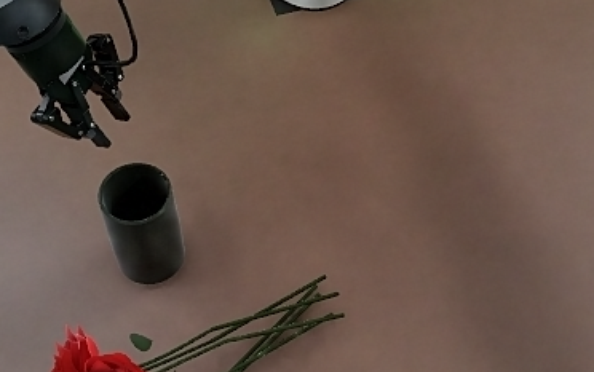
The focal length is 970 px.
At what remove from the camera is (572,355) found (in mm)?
1285

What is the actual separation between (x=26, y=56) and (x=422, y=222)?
60.8cm

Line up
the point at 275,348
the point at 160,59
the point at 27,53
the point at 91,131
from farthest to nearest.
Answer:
the point at 160,59 > the point at 275,348 > the point at 91,131 > the point at 27,53

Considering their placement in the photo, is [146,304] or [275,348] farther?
[146,304]

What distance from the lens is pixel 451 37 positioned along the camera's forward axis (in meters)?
1.57

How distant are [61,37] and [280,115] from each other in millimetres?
490

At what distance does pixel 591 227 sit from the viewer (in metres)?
1.39

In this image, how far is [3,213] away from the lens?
4.575ft

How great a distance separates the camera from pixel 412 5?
1607 mm

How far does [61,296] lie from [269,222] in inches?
11.73

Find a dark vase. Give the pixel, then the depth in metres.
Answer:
(133, 189), 1.281 metres

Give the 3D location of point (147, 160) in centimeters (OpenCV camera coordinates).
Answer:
(-21.8, -3.8, 144.2)

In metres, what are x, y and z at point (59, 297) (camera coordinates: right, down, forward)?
(-0.317, 0.150, 1.327)

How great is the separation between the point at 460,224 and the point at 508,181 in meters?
0.11

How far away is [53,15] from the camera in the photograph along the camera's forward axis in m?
1.03

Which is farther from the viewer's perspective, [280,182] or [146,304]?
[280,182]

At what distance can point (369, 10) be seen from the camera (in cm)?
160.0

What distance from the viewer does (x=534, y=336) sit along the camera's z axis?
4.263 feet
